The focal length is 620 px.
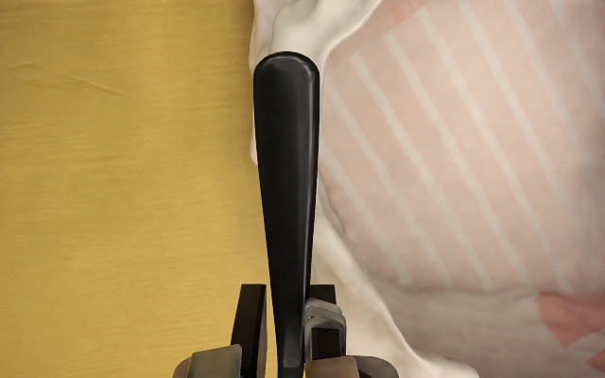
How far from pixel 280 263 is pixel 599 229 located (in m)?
0.314

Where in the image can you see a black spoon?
(295,129)

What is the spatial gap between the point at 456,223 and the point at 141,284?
212mm

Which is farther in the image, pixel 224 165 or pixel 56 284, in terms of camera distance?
pixel 56 284

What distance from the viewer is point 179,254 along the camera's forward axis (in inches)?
16.22

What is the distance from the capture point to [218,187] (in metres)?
0.394

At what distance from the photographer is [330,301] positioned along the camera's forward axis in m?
0.160

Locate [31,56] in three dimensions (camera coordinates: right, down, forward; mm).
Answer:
(-156, -76, 359)

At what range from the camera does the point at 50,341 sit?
0.437 metres

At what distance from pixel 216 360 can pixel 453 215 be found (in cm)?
29.9

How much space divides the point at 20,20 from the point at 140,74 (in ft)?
0.233

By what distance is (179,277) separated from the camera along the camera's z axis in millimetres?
419

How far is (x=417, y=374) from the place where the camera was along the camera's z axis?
0.234 metres

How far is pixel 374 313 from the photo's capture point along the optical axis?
222mm

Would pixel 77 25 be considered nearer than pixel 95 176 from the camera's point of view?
Yes

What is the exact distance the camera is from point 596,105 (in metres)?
0.372

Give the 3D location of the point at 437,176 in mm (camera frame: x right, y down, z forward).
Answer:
(83, -8, 386)

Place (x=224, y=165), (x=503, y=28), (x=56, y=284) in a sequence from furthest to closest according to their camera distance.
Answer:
(x=56, y=284) > (x=224, y=165) > (x=503, y=28)
